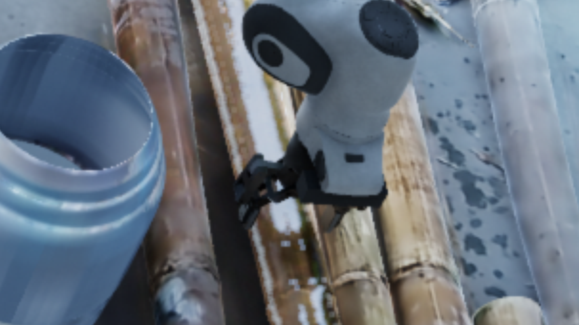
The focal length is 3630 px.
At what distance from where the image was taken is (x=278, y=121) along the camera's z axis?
156.76 inches

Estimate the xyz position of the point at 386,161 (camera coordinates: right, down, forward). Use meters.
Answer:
(0.108, -0.001, 4.037)

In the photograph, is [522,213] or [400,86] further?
[522,213]

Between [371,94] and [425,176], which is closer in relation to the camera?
[371,94]

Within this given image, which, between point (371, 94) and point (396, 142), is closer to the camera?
point (371, 94)

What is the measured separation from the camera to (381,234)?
157.38 inches

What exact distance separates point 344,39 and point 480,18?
0.635m

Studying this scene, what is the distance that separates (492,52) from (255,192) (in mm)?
490

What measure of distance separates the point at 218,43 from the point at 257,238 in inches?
10.52

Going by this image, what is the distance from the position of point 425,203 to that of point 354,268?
0.128 m

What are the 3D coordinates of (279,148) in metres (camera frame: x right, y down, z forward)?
(-0.010, -0.016, 3.955)

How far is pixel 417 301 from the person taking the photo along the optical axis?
3.922 metres

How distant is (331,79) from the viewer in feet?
12.113

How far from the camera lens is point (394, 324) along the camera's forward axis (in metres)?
3.911

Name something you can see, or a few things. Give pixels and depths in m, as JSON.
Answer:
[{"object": "container", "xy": [0, 182], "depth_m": 3.519}, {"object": "grey bamboo pole", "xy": [555, 238], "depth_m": 4.055}]

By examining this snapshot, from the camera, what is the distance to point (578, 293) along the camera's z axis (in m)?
4.010

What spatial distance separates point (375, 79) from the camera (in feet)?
12.025

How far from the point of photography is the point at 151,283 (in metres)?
3.860
